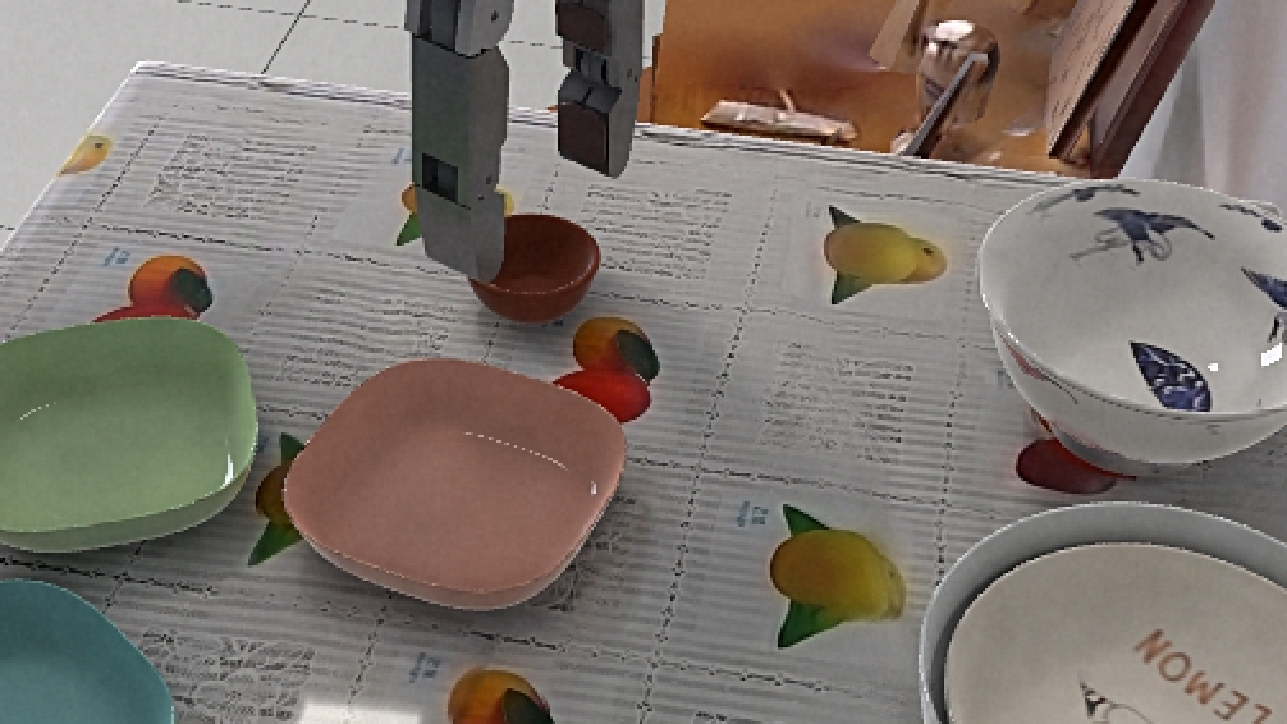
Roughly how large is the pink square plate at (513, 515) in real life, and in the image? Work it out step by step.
Real span ≈ 14.0 cm
Opposite edges: (315, 434), (593, 527)
Span in the image = √((593 - 315)² + (527 - 434)²) = 293 px
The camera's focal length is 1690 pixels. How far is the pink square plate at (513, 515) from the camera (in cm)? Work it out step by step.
Depth = focal length · real span / span in the image = 1690 · 14.0 / 293 = 80.8 cm
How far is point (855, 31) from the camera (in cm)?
150.5
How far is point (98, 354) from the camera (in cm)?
85.4
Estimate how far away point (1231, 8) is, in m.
1.44
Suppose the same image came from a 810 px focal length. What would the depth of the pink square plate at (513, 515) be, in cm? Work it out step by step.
Depth = focal length · real span / span in the image = 810 · 14.0 / 293 = 38.7 cm
